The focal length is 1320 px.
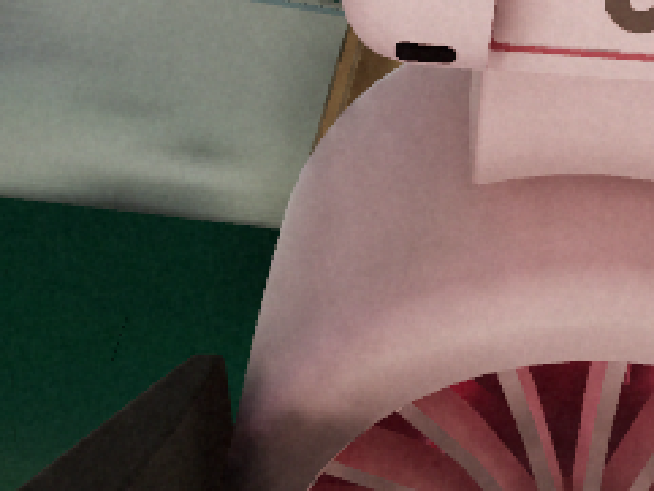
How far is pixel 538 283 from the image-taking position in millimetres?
94

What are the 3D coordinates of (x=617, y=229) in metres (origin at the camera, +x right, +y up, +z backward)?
(0.022, 0.001, -0.098)

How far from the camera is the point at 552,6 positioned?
0.094 m

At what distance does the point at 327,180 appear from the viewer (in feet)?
0.414

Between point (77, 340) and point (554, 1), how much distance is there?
0.229 m

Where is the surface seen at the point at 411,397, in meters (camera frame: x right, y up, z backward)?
(0.006, -0.011, -0.097)

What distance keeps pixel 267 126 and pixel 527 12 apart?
0.166 m

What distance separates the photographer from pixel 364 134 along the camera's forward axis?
12.7cm

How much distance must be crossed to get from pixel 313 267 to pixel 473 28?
30 millimetres

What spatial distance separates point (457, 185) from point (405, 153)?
10 mm

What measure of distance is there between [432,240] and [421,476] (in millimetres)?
19

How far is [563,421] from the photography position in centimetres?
11.1

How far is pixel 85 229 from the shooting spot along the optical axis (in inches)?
11.26

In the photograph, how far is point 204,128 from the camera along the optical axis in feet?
0.846

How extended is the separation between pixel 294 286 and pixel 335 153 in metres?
0.020

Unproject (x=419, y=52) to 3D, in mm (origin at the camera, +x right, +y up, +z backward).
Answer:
(7, 14, -93)

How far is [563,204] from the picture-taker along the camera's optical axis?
0.101 meters

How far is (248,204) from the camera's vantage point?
27.2cm
